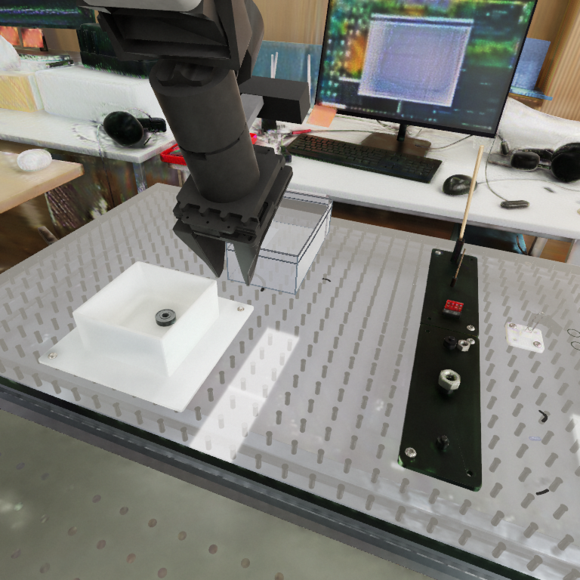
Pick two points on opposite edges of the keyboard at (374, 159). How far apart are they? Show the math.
Physical size ≈ 43.0 cm
Edges: (290, 143), (437, 172)
Size in pixels = √((437 - 290)² + (172 - 143)²) = 150 px
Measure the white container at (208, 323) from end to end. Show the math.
Physical size ≈ 15.3 cm
Edges: (92, 296), (207, 376)
Size in pixels = √((207 - 92)² + (376 - 296)²) = 140 px
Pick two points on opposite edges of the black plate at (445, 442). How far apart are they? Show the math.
Physical size ≈ 7.1 cm
Edges: (407, 400), (480, 412)
Size in pixels = √((480 - 407)² + (412 - 400)²) = 74 px
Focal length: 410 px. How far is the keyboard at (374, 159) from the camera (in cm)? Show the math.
Distance from the camera = focal length × physical size / size in pixels = 410 × 43.0 / 150 = 117.5 cm
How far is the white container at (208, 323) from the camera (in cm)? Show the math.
Distance from the camera = focal length × physical size / size in pixels = 410 × 15.3 / 140 = 44.8 cm
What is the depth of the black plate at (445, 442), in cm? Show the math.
Distance from the camera = focal length × physical size / size in pixels = 410 × 7.1 / 74 = 39.3 cm
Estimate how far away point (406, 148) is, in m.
1.260
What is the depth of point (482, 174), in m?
1.142
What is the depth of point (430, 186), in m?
1.048
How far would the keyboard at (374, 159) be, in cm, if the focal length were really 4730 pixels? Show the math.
Distance from the camera = focal length × physical size / size in pixels = 4730 × 43.0 / 150 = 1355.9 cm
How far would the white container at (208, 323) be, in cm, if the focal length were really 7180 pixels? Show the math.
Distance from the camera = focal length × physical size / size in pixels = 7180 × 15.3 / 140 = 784.7 cm
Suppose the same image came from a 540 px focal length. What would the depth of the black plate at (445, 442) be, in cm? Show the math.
Distance from the camera = focal length × physical size / size in pixels = 540 × 7.1 / 74 = 51.8 cm
